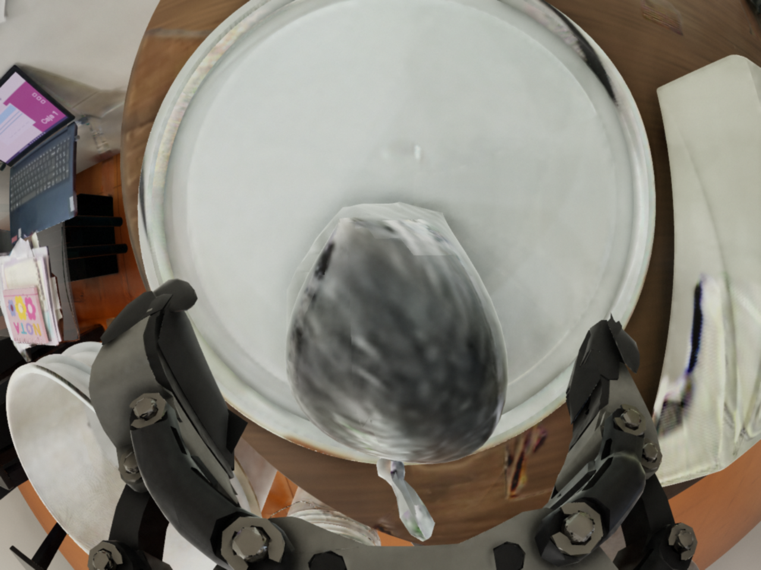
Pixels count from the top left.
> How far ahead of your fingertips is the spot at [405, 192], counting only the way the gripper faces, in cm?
7 cm
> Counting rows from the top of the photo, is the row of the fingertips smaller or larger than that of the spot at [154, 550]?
smaller
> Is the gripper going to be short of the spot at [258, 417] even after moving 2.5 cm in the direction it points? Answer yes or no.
no
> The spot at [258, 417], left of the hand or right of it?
left
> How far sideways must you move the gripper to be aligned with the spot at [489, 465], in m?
0.07 m right
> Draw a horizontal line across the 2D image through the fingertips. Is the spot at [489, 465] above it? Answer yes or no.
no
